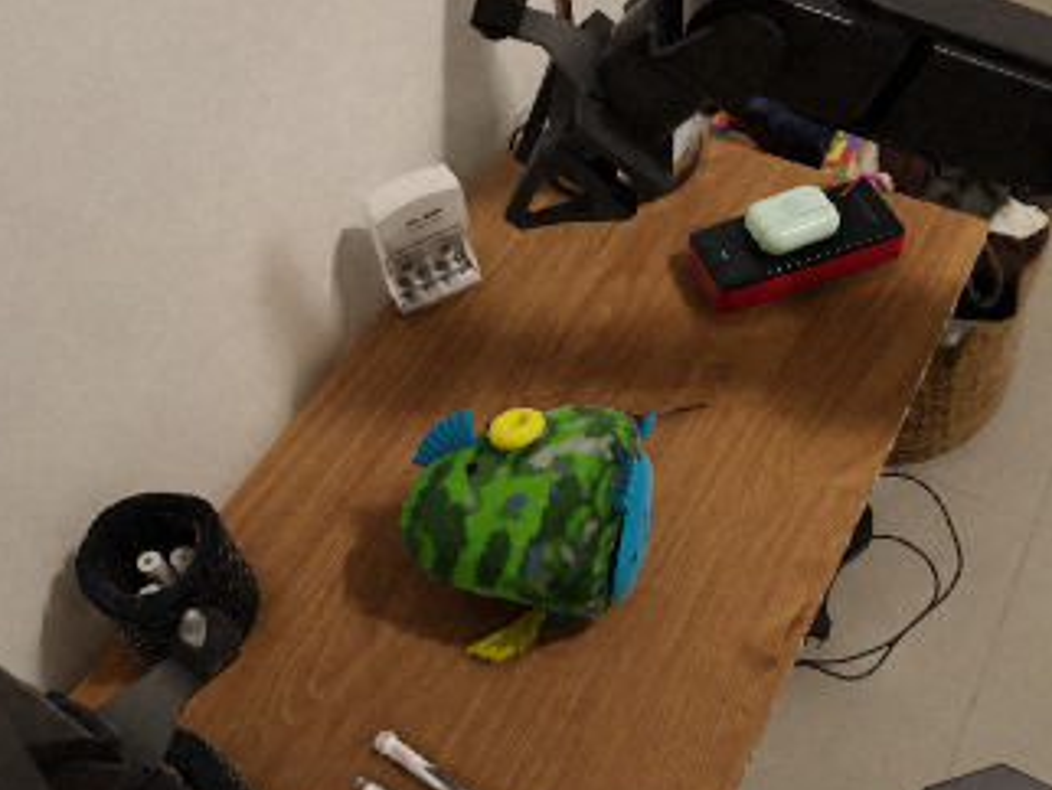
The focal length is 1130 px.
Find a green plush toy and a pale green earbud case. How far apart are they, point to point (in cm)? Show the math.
Green plush toy: at (494, 507), depth ≈ 63.2 cm
Pale green earbud case: at (795, 226), depth ≈ 80.6 cm
Offset across the image ≈ 27.1 cm
Depth offset = 80.6 - 63.2 = 17.4 cm
Straight-line distance = √(offset across the image² + depth offset²) = √(27.1² + 17.4²) = 32.2 cm
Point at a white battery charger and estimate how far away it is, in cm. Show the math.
Position in the image: (436, 252)
Edges: (379, 253), (470, 224)
Span in the image = √((470 - 379)² + (253 - 224)²) = 96 px
Physical span ≈ 7.0 cm
Depth = focal length × physical span / span in the image = 1130 × 7.0 / 96 = 82.4 cm
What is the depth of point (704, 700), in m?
0.662
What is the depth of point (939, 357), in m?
1.463
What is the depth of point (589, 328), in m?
0.839
